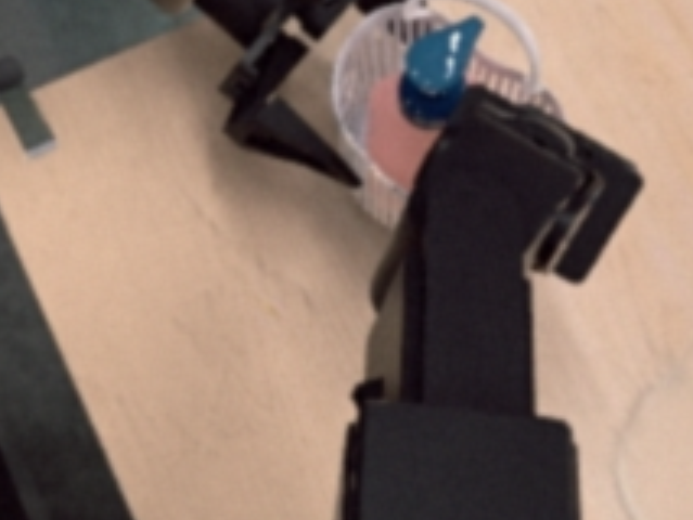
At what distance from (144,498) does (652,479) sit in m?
0.291

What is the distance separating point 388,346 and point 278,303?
1.089ft

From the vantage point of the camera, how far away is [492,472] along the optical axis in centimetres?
65.4

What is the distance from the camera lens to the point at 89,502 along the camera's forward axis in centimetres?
166.1

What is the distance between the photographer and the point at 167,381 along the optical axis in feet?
3.491

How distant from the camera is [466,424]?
66.8cm

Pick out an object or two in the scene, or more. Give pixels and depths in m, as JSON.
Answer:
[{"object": "white basket", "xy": [398, 14], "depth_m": 1.040}]

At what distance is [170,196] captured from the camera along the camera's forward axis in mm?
1107

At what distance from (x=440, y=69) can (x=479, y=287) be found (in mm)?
213

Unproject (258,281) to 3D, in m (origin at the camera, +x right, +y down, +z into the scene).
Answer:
(-0.053, 0.013, 1.086)

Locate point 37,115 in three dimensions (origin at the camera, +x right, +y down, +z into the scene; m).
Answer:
(-0.196, -0.092, 1.124)

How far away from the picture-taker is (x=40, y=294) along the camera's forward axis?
1.086m

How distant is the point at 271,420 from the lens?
1.055 m

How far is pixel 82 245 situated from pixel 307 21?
0.201 m

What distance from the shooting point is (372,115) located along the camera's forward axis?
102.7 centimetres
